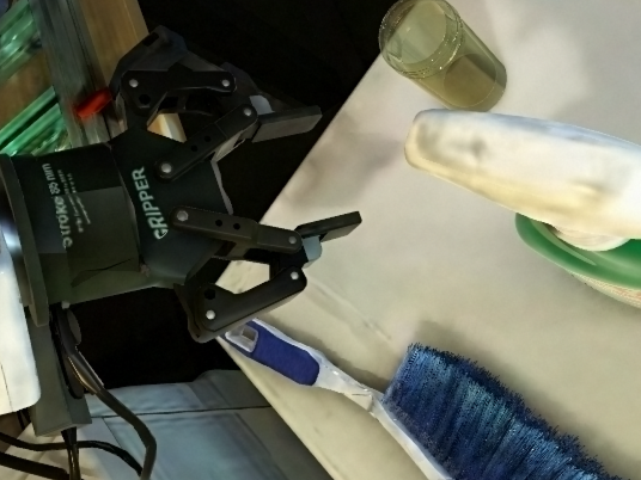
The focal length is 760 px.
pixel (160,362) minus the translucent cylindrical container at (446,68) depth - 1423 millimeters
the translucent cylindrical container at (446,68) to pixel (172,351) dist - 1518 millimeters
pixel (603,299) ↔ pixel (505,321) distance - 59 millimeters
